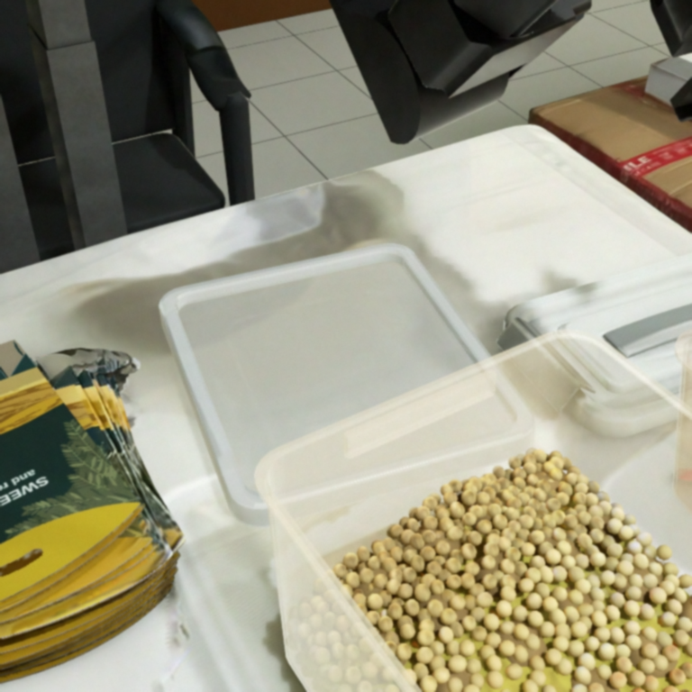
- i need the depth for the surface at [592, 575]
- It's about 0.558 m away.
- Please report the distance between the lens and the surface at [371, 577].
- I'd say 0.572 m.
- What depth does the camera see the surface at [198, 177] at?
- Its depth is about 1.665 m.
- Tell me how far it is between the surface at [198, 177] and the surface at [643, 121].
- About 0.758 m.
- How far would I have to move to get from the surface at [386, 50] to the surface at [371, 577] in a straight line?
- About 0.391 m apart.
- Give the depth of the surface at [386, 50] relative to the camera.
- Looks like 0.755 m.
